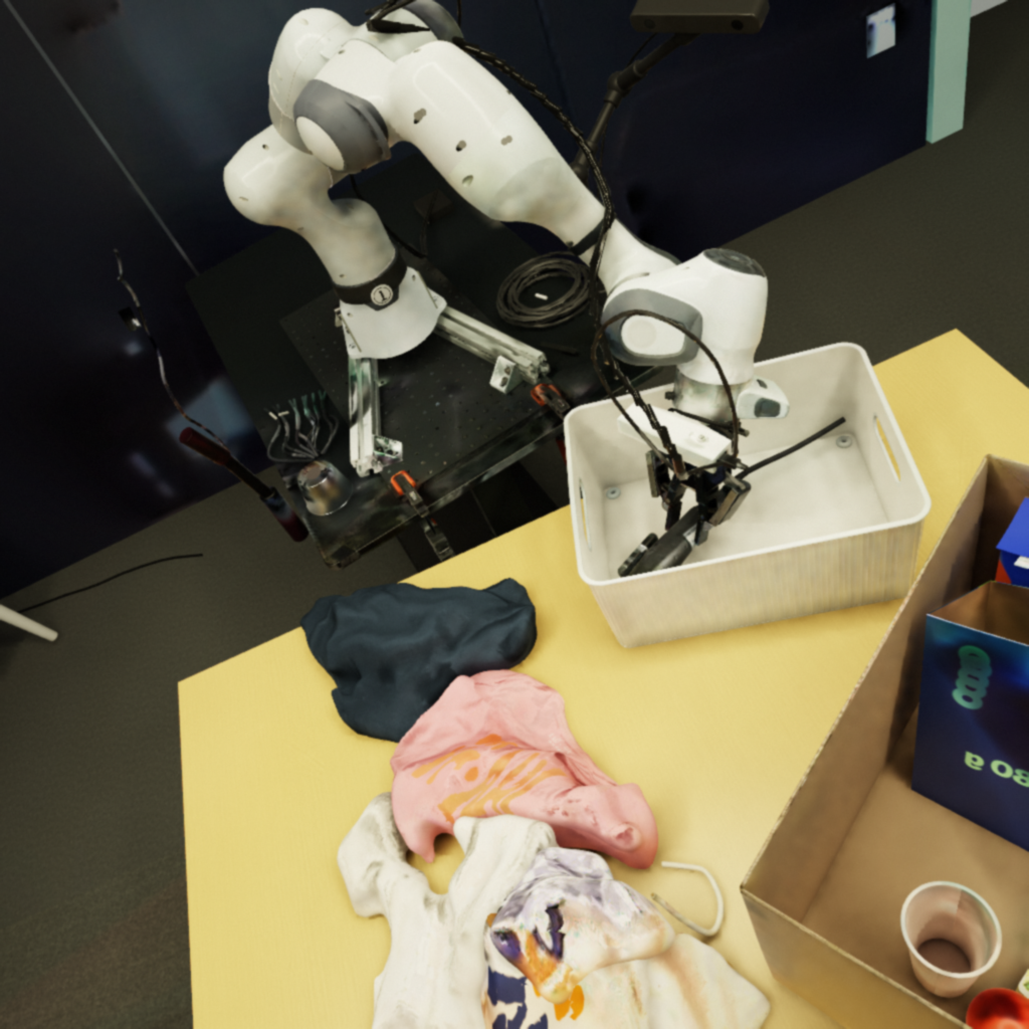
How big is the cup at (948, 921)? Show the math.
Actual size ≈ 9.2 cm
Endpoints: (936, 881), (968, 987)
Size in pixels = √((968 - 936)² + (987 - 881)²) = 111 px
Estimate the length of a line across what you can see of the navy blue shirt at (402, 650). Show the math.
Actual size ≈ 28.3 cm
Endpoints: (334, 681), (528, 594)
Size in pixels = √((528 - 334)² + (681 - 594)²) = 213 px
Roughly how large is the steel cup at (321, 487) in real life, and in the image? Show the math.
Actual size ≈ 8.5 cm
Endpoints: (302, 468), (341, 507)
Size in pixels = √((341 - 302)² + (507 - 468)²) = 55 px
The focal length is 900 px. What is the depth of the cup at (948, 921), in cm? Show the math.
Distance from the camera = focal length · actual size / size in pixels = 900 · 9.2 / 111 = 74.6 cm
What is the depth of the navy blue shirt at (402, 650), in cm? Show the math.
Distance from the camera = focal length · actual size / size in pixels = 900 · 28.3 / 213 = 119.6 cm
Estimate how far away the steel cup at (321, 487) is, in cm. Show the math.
Distance from the camera = focal length · actual size / size in pixels = 900 · 8.5 / 55 = 139.1 cm
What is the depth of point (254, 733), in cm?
122.4
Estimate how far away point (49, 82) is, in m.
1.92
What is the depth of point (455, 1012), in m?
0.90
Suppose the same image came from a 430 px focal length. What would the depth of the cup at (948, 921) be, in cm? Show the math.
Distance from the camera = focal length · actual size / size in pixels = 430 · 9.2 / 111 = 35.6 cm
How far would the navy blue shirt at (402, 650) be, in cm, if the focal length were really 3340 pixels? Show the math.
Distance from the camera = focal length · actual size / size in pixels = 3340 · 28.3 / 213 = 443.8 cm
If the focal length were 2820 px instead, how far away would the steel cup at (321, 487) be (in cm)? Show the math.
Distance from the camera = focal length · actual size / size in pixels = 2820 · 8.5 / 55 = 435.8 cm
